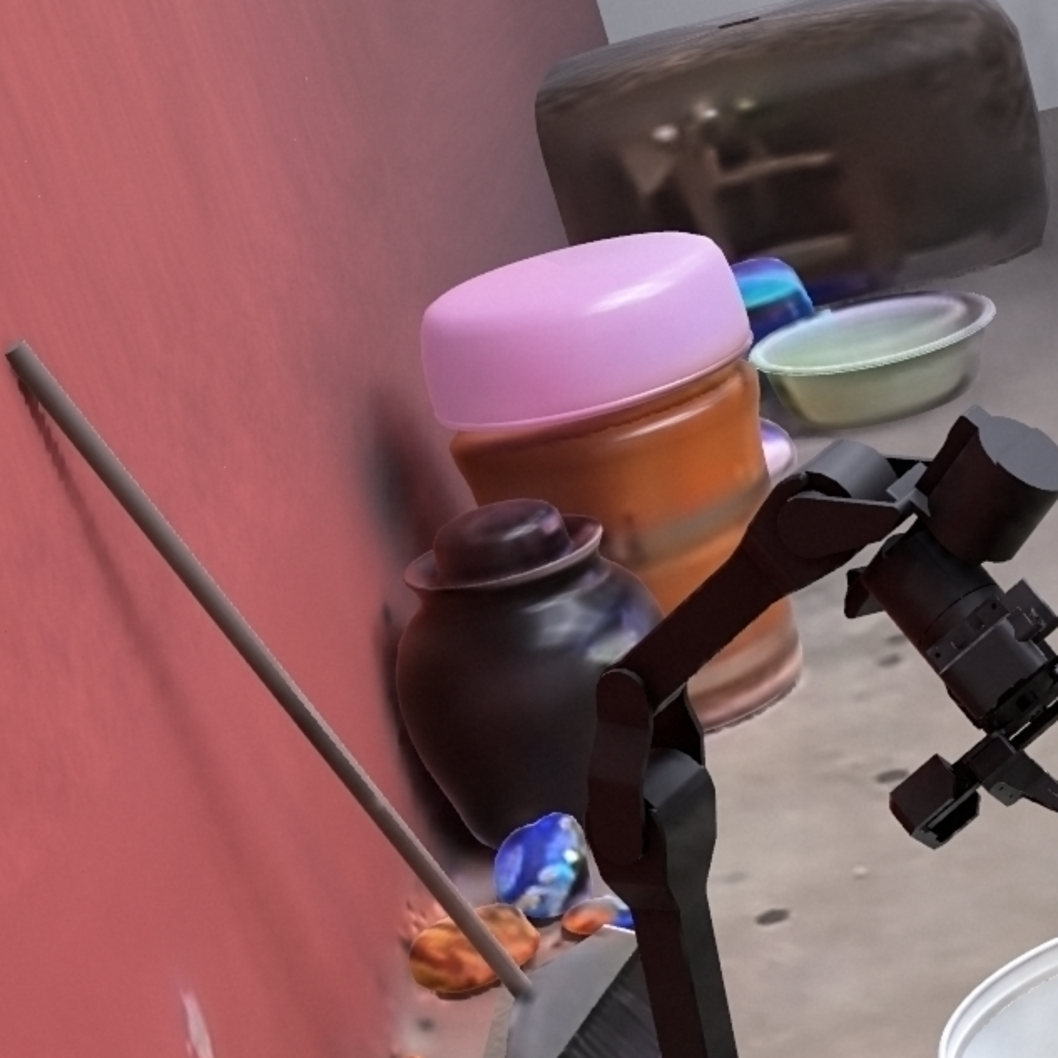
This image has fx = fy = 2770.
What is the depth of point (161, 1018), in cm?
184.7
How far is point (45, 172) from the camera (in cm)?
204.4
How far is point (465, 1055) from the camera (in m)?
2.320
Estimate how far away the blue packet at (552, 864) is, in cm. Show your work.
Actual size ≈ 8.8 cm
Edge pixels: (493, 875), (588, 858)
Apparent size = sqrt((588 - 493)^2 + (875 - 858)^2) = 97 px
Distance = focal length * actual size / apparent size = 2770 * 8.8 / 97 = 251.3 cm
